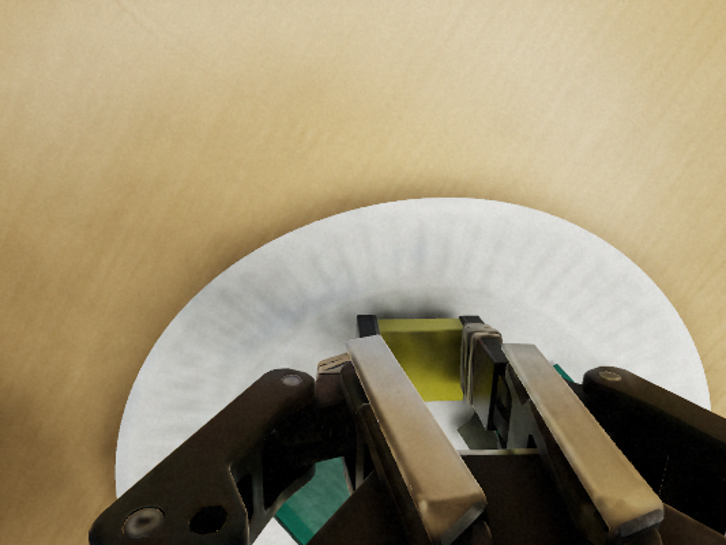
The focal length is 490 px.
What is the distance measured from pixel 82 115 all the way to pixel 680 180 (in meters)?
0.205

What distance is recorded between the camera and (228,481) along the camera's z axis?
8.5cm

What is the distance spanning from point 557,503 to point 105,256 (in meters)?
0.157

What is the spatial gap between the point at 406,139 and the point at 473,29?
4.0 cm

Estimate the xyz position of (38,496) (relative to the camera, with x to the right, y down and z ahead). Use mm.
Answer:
(-131, 91, 197)

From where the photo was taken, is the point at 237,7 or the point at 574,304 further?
the point at 574,304

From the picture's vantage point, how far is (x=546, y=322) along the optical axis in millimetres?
179

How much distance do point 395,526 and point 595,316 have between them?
0.126 m

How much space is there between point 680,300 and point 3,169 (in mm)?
246

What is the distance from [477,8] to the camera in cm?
15.4

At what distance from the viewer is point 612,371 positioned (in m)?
0.127

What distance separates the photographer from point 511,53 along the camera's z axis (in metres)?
0.159

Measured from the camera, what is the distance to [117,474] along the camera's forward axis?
6.71 inches

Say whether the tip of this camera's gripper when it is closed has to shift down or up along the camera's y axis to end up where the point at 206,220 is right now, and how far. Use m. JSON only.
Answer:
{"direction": "up", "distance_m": 0.043}

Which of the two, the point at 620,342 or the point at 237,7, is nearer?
the point at 237,7

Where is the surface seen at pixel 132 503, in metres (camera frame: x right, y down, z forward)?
(-0.038, 0.038, 0.080)

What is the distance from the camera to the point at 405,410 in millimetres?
94

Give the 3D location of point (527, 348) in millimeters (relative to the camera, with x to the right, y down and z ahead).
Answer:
(42, 19, 123)

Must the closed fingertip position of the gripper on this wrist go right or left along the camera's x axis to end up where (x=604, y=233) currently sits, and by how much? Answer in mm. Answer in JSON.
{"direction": "right", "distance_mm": 69}

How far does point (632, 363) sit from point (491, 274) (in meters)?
0.068

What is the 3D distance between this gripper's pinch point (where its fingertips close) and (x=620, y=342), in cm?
7.6

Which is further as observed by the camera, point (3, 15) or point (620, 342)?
point (620, 342)

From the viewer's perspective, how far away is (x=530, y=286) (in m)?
0.169

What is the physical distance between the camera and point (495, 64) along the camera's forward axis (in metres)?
0.159

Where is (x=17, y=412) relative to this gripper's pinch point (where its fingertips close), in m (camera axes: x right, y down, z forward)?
(-0.151, 0.029, 0.011)
